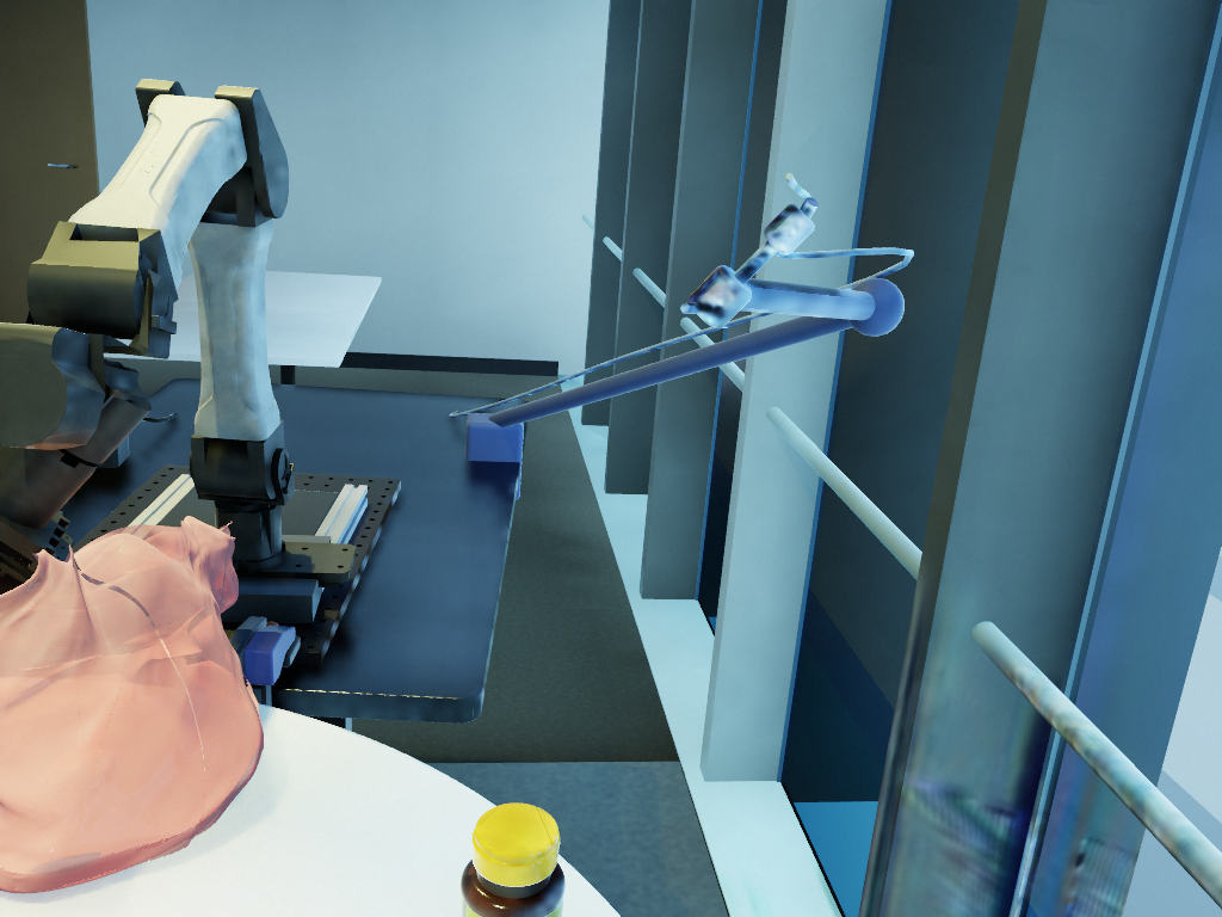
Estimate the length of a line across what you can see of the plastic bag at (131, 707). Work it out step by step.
Real size ≈ 19.2 cm
Edges: (131, 525), (131, 866)
Size in the image = 866 - 525 = 341 px
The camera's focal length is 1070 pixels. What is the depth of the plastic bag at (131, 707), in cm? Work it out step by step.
Depth = focal length × real size / size in the image = 1070 × 19.2 / 341 = 60.2 cm
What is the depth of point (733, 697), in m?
2.46
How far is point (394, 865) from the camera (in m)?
0.62
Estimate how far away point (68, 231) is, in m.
0.70
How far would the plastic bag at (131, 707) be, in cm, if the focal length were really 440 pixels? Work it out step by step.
Depth = focal length × real size / size in the image = 440 × 19.2 / 341 = 24.8 cm
